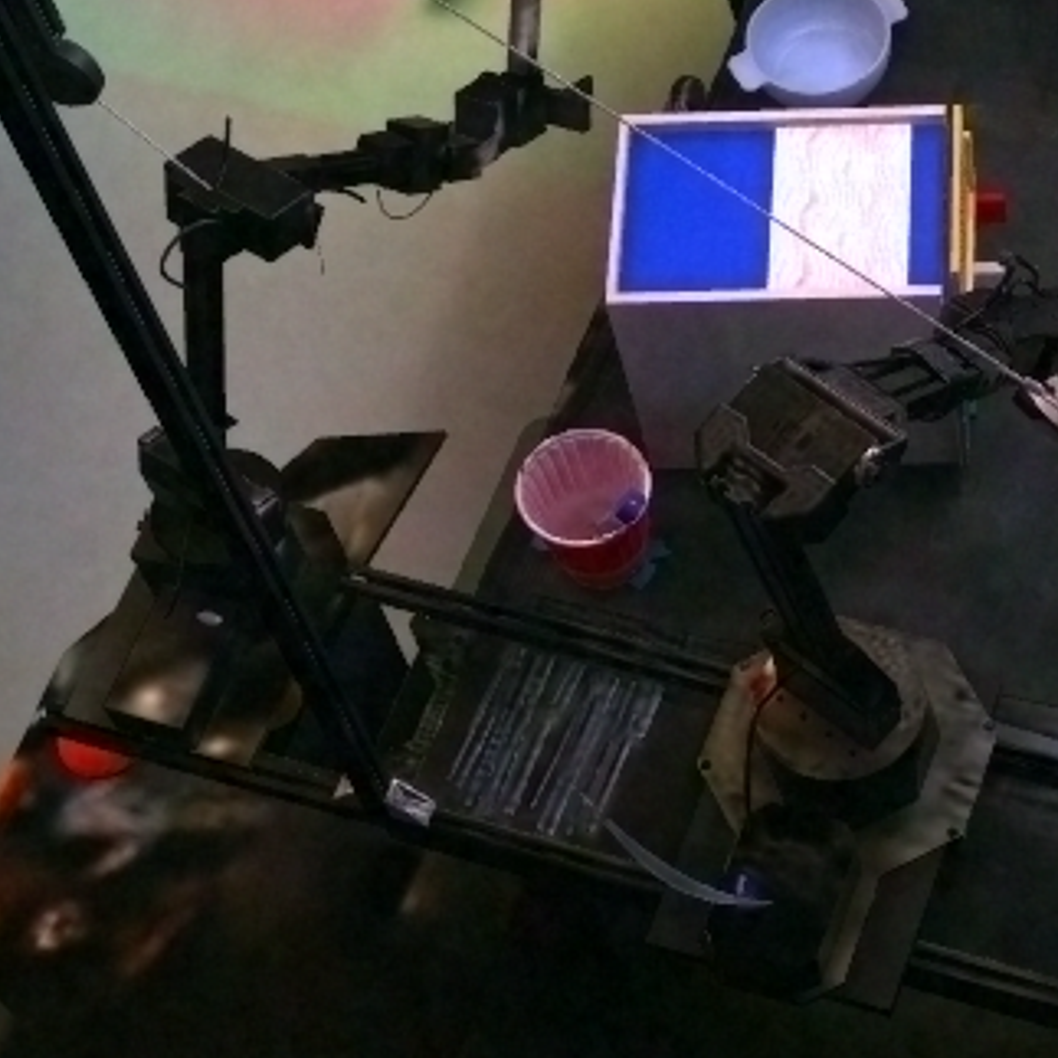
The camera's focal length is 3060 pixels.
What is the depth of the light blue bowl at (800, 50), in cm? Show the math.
Actual size: about 12.4 cm
Edge pixels: (753, 13), (887, 66)
Apparent size = sqrt((887 - 753)^2 + (66 - 13)^2) = 144 px
Distance = focal length * actual size / apparent size = 3060 * 12.4 / 144 = 263.5 cm
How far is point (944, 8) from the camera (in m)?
2.60
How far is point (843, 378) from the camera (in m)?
1.91
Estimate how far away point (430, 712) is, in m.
2.32
